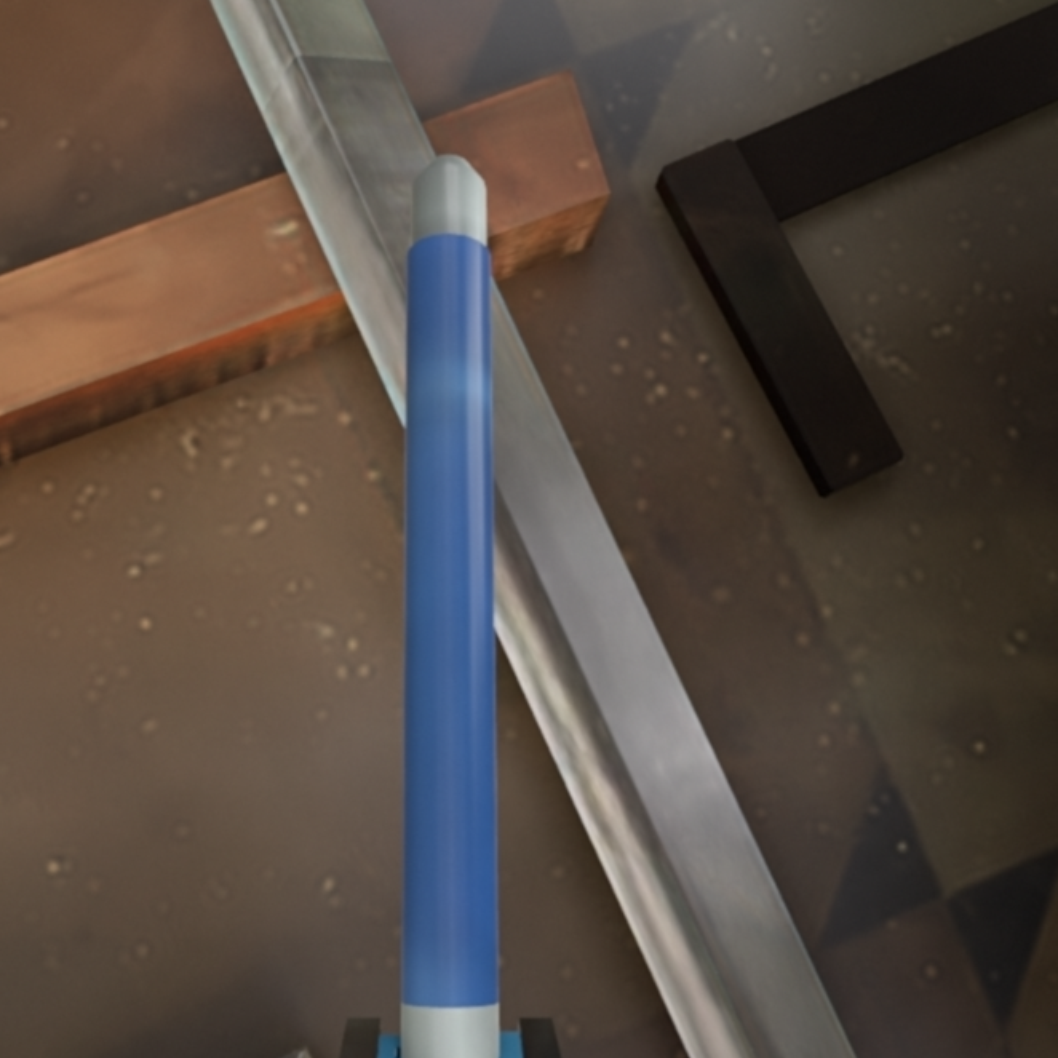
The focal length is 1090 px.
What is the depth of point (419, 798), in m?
0.113
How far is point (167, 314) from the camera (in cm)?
32.3
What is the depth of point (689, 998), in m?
0.299
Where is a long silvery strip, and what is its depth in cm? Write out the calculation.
Pixel: (740, 972)
Edges: (637, 939), (771, 877)
Size in pixels = sqrt((771 - 637)^2 + (939 - 877)^2) = 148 px
Physical size ≈ 4.3 cm
Distance from the camera = focal length * physical size / size in pixels = 1090 * 4.3 / 148 = 31.7 cm
